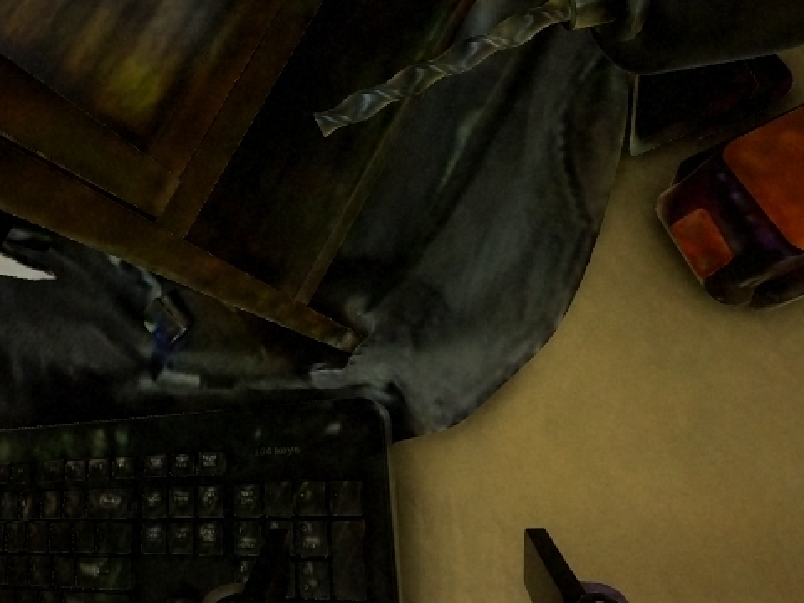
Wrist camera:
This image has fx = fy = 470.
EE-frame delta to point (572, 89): 9cm right, then 20cm up, then 8cm forward
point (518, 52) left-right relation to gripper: right
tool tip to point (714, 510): 14cm
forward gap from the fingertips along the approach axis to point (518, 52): 13cm
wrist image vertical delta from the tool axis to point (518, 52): 24cm up
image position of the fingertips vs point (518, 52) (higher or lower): lower
